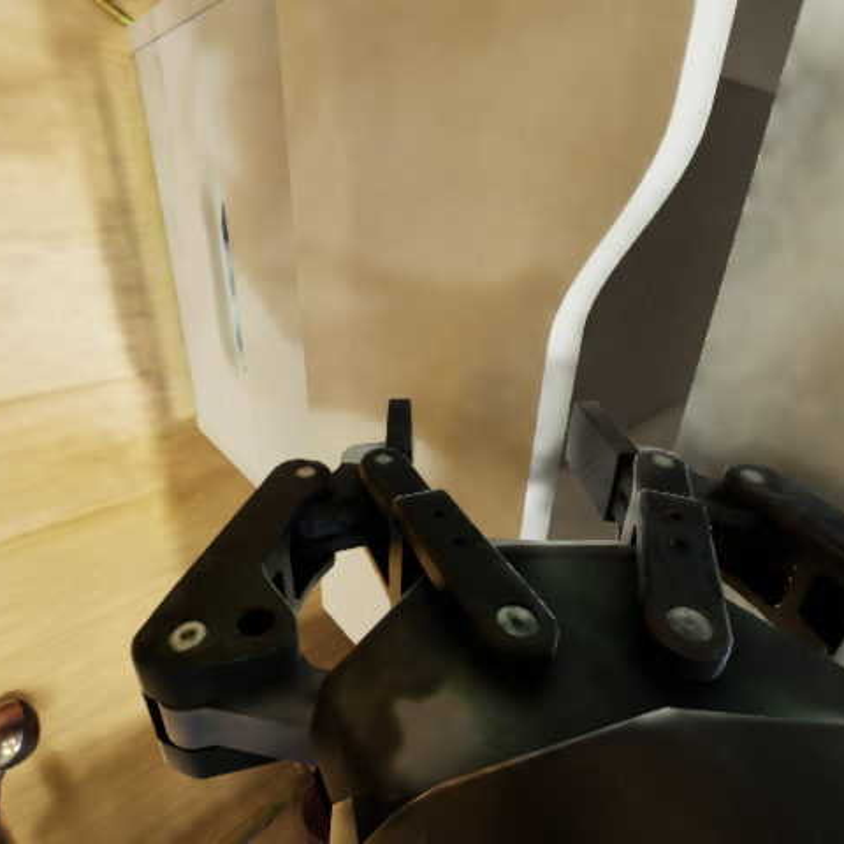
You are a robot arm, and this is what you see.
**Question:** In the wrist view, how should the gripper be shifted to sit in line with the drawer at pixel (183, 194), in cm? Number only. Count right and down as positive.
**Answer:** (-20.3, -6.0)

**Question:** How far left or right should I steer the arm to line up with the spot at (162, 104), in cm? Number only. Count right as positive.
**Answer:** -21.2

**Question:** Please state the horizontal and vertical adjustment that aligns the gripper's axis with the spot at (210, 271). In cm, please. Number only. Use signs: + is right and down.
**Answer:** (-18.2, -0.5)

**Question:** Before grasping the spot at (196, 380), does the gripper need to go left? True or false?
**Answer:** true

**Question:** depth from camera for the drawer at pixel (183, 194)
In cm, please. Number only.
**Answer:** 40.3

**Question:** Give the along-axis distance from the fingertip plane to the spot at (162, 104). In cm, please. Number only.
**Answer:** 30.0

**Question:** From the camera, how far is the spot at (210, 271), in cm? Number only.
**Answer:** 40.3

